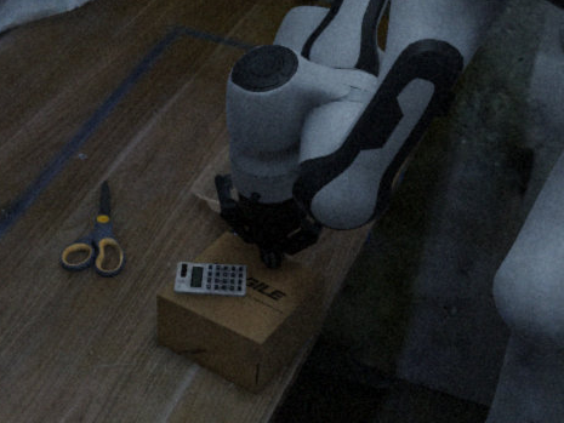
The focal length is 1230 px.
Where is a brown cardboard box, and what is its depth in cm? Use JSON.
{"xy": [203, 332], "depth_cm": 147.8}
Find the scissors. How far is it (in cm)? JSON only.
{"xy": [101, 236], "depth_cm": 168.5}
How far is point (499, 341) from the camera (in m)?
2.581
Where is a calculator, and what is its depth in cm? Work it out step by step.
Position in the image: (206, 278)
Edge pixels: (176, 277), (246, 281)
Apparent size = sqrt((246 - 176)^2 + (281 - 277)^2) = 70 px
Real size ≈ 8.5 cm
Depth = focal length * real size / apparent size = 1230 * 8.5 / 70 = 149.4 cm
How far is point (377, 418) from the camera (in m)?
2.638
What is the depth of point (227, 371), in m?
1.489
